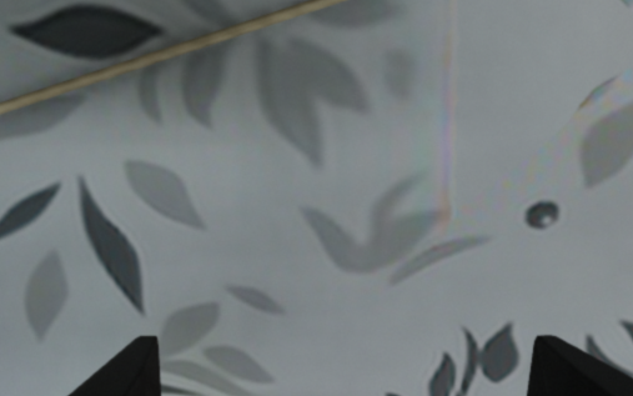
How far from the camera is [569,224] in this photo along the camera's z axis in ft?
0.95

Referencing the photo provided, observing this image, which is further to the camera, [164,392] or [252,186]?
[164,392]

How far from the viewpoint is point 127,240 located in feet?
0.94

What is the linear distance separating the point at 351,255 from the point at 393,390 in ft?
0.16

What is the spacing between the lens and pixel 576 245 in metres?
0.29

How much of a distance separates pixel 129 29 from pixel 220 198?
0.05 metres

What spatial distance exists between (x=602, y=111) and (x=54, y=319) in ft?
0.53

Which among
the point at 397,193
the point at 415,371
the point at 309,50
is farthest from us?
the point at 415,371

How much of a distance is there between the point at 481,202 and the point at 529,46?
4.6 cm

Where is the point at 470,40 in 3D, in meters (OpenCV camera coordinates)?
(0.039, -0.040, 0.261)

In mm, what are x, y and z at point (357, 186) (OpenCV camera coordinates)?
(11, -3, 280)

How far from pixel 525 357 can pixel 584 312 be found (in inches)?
0.88

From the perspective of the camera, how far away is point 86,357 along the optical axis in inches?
11.97

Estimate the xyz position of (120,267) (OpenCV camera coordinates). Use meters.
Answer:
(-0.055, 0.020, 0.289)

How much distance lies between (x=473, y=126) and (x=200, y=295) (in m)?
0.09

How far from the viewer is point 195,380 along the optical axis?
1.015ft

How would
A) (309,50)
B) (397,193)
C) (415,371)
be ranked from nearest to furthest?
(309,50), (397,193), (415,371)

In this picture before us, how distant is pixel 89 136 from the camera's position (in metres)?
0.27

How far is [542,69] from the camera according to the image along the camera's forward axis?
0.27 m

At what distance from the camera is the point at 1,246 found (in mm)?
284

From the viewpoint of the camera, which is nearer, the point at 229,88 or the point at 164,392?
the point at 229,88

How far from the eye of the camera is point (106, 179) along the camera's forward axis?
0.904ft
